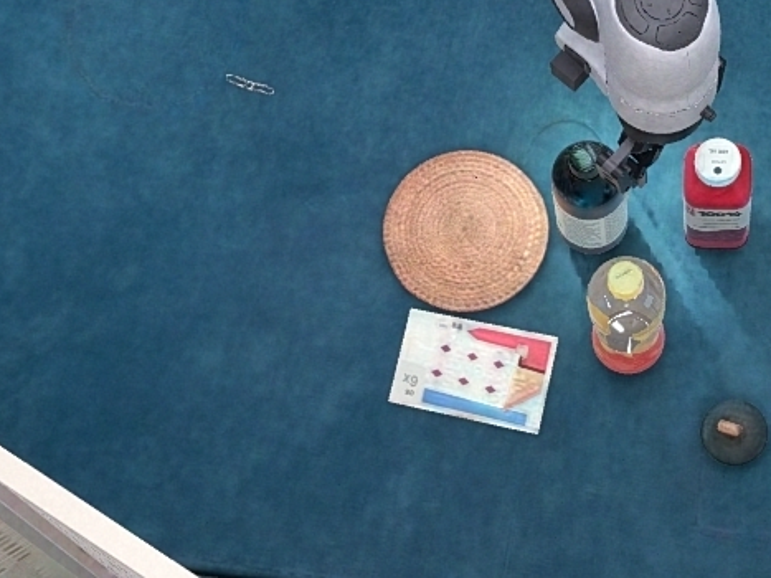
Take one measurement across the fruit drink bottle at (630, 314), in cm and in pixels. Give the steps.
Actual span ≈ 6.3 cm
Endpoints: (589, 314), (663, 314)
Span in the image = 663 - 589 = 74 px
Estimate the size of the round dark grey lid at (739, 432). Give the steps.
Actual span ≈ 6.1 cm
Endpoints: (700, 432), (767, 432)
Span in the image = 767 - 700 = 67 px
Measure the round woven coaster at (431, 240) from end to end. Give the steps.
Actual span ≈ 15.4 cm
Endpoints: (407, 289), (523, 173)
Span in the image = √((523 - 407)² + (289 - 173)²) = 164 px
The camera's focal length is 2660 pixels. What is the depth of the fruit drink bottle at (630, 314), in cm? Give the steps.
Distance = focal length · actual span / span in the image = 2660 · 6.3 / 74 = 226.5 cm
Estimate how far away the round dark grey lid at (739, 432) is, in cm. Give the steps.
Distance = focal length · actual span / span in the image = 2660 · 6.1 / 67 = 242.2 cm
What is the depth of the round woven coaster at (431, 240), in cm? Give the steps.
Distance = focal length · actual span / span in the image = 2660 · 15.4 / 164 = 249.8 cm
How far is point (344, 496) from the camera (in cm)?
243.6
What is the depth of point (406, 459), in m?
2.44
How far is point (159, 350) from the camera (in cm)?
249.3
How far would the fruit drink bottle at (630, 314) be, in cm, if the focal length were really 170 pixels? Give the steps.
Distance = focal length · actual span / span in the image = 170 · 6.3 / 74 = 14.5 cm
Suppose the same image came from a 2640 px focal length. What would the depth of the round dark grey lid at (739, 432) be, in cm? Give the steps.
Distance = focal length · actual span / span in the image = 2640 · 6.1 / 67 = 240.4 cm
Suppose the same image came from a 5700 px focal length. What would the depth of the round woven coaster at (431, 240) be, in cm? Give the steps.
Distance = focal length · actual span / span in the image = 5700 · 15.4 / 164 = 535.2 cm
